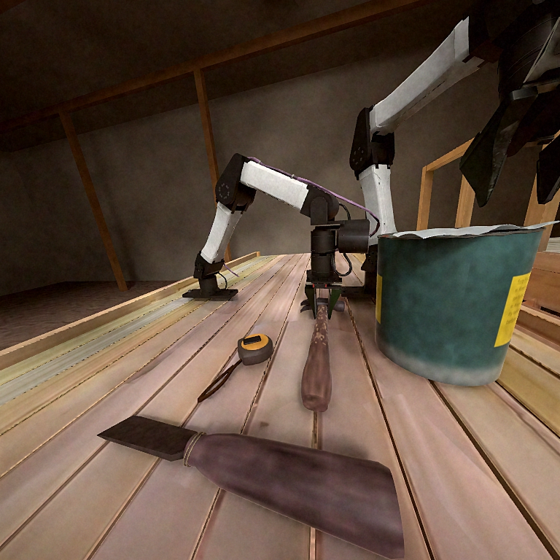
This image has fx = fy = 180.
Input: what is distance of the chisel at pixel (241,468) to the camera
A rough figure will do.
Output: 15 cm
Input: What's the depth of point (527,403) in this frame? A rough figure will do.
Output: 21 cm
Input: Point (529,242) — depth? A rough figure will do.
Output: 19 cm
Input: Find the distance between point (186,375) and the camera. A rough figure will do.
Output: 31 cm
Input: Depth estimate for point (373,406), please. A rough figure will do.
Output: 23 cm
